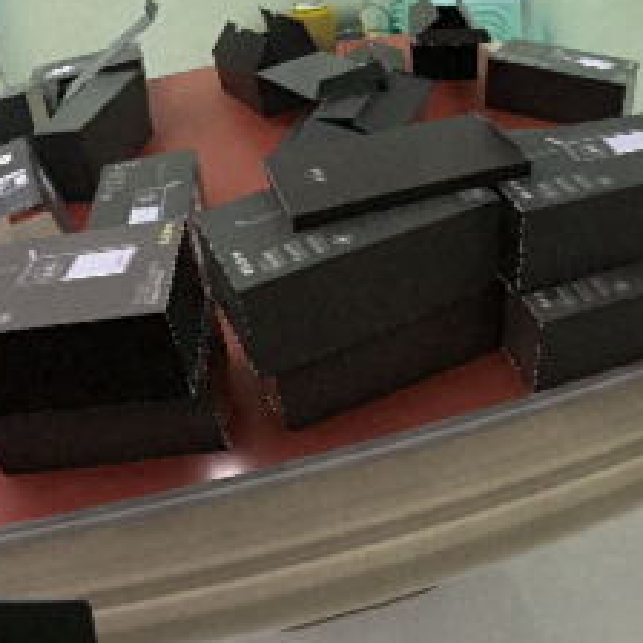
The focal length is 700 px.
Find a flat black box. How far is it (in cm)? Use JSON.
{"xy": [305, 202], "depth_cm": 42.6}
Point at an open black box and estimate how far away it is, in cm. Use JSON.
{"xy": [449, 58], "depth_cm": 94.5}
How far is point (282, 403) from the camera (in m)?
0.46
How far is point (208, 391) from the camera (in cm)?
43.1
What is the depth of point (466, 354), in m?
0.52
